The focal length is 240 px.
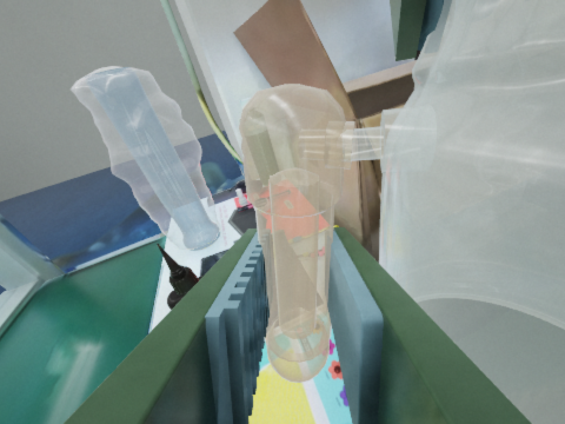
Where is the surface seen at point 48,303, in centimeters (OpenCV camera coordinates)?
(-48.5, 19.2, 54.6)

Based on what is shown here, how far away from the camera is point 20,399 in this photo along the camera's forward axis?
369 mm

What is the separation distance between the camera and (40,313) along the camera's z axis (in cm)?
52.3

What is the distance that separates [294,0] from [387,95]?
0.613 meters

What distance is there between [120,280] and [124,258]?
0.089 metres

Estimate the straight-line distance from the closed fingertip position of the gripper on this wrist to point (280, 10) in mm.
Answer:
371

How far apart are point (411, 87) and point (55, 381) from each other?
3.590 ft

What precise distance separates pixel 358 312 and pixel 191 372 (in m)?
0.023

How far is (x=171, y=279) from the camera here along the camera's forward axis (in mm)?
283

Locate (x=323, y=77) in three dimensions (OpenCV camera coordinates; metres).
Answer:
(0.064, -0.201, 0.356)

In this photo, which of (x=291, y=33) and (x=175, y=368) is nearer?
(x=175, y=368)

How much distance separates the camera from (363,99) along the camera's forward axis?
2.446 ft

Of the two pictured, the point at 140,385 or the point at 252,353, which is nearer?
the point at 140,385

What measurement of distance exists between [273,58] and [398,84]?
0.504 m

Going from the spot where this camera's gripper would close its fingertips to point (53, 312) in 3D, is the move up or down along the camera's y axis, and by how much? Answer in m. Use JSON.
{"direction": "down", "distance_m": 0.183}

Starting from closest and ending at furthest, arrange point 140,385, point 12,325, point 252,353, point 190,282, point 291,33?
point 140,385
point 252,353
point 190,282
point 291,33
point 12,325

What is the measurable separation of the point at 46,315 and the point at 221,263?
67.3 centimetres

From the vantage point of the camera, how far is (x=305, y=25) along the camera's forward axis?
0.293 metres

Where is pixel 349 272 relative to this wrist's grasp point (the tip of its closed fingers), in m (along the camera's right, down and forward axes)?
(0.008, -0.005, -0.034)

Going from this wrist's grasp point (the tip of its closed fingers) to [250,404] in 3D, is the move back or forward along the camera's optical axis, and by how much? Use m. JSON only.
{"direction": "back", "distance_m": 0.037}

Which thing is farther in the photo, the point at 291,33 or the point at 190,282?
the point at 291,33

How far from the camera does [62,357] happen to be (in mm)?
411

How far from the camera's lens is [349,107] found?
0.356m

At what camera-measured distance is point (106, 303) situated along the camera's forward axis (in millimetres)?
493

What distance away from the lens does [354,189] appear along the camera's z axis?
0.454 meters

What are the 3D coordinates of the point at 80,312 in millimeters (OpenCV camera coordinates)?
(-381, 192, 491)

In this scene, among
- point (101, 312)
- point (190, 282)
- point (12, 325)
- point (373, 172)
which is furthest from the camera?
point (12, 325)
